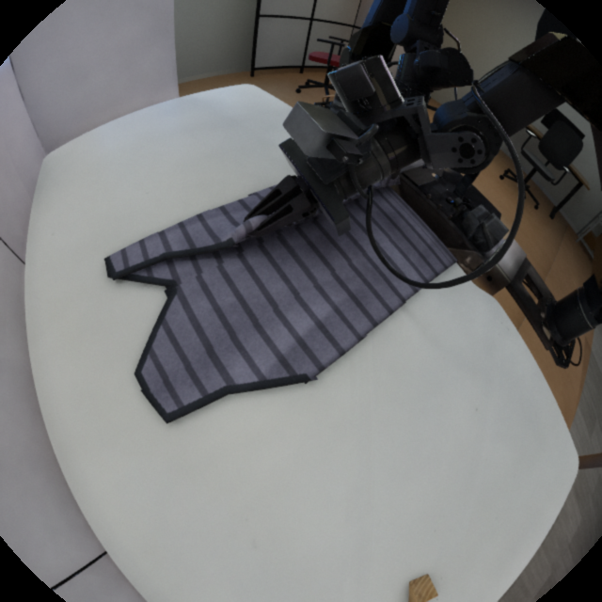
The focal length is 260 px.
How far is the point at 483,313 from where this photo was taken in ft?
1.02

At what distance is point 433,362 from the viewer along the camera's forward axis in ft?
0.88

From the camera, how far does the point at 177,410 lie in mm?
204

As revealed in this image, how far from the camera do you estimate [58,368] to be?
0.20 m

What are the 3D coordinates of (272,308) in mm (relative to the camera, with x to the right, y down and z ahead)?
(-29, 8, 262)

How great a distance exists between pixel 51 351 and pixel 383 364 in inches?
14.81

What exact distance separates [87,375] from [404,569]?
1.281ft

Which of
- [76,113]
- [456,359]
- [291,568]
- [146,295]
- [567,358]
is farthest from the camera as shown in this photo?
[76,113]

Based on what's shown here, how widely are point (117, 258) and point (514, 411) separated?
1.778 ft

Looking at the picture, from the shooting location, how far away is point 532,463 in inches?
8.55

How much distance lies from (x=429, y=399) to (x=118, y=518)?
1.129 ft

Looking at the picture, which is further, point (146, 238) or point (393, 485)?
point (146, 238)

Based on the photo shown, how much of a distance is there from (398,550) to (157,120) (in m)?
0.81

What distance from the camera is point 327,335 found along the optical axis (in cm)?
25.8

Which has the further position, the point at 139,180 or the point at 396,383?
the point at 139,180

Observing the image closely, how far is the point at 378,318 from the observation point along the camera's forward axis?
27.5cm

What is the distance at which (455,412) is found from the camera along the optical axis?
0.24 m

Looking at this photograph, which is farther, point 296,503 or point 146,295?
point 146,295

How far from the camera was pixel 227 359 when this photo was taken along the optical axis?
232 millimetres

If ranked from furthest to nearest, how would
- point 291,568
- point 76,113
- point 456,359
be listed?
1. point 76,113
2. point 456,359
3. point 291,568

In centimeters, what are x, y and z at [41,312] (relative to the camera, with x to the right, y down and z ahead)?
(-32.5, 1.5, 21.6)

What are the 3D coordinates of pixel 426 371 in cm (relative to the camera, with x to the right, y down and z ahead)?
(13.9, 7.7, 26.1)

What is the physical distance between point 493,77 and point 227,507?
0.45m
